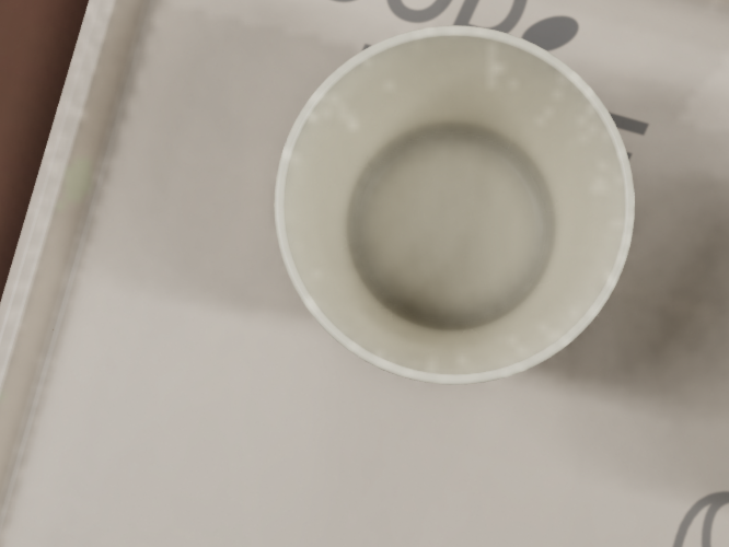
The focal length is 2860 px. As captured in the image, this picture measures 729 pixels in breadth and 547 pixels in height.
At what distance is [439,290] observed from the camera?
2.287 ft

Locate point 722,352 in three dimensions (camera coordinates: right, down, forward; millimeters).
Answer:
(88, 19, 701)

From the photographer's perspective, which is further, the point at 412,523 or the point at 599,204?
the point at 412,523

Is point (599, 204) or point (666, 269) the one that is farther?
point (666, 269)

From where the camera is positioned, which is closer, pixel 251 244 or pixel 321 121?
pixel 321 121

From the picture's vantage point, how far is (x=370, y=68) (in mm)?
630

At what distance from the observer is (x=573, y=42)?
705mm

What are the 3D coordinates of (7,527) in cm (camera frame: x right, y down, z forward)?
(-8.8, 6.2, 70.2)

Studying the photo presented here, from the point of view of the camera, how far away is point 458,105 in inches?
26.75

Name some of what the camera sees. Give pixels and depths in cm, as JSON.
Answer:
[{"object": "white cup", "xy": [392, 164], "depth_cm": 69.9}]

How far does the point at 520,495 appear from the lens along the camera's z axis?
70.0cm

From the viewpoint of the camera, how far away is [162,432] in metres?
0.702

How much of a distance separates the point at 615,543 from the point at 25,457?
146 millimetres

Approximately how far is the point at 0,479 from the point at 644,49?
0.624 ft

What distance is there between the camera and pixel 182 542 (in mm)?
701

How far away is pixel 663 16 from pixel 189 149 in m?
0.121

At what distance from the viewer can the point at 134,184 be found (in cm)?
70.6
